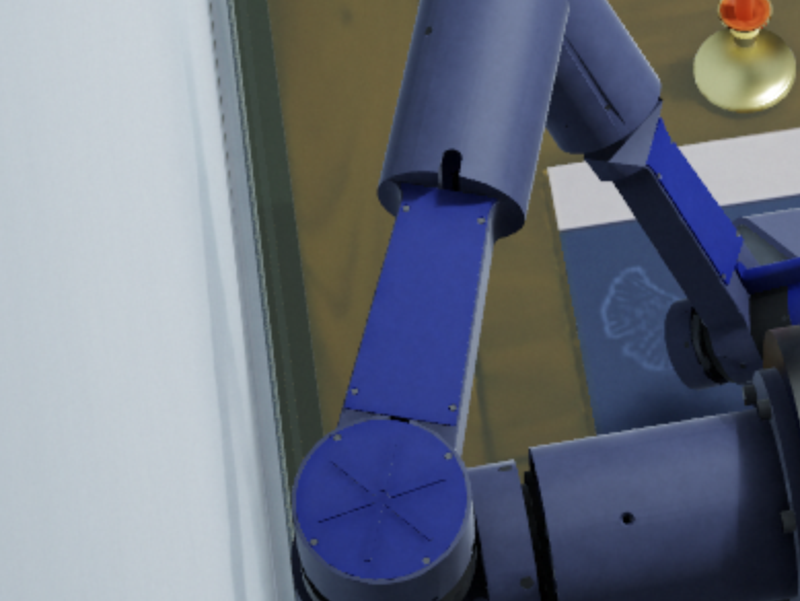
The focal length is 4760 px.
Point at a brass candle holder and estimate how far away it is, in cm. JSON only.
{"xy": [737, 56], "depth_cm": 306.6}
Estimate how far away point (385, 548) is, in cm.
219.9
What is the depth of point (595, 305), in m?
2.986
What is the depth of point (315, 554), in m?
2.197
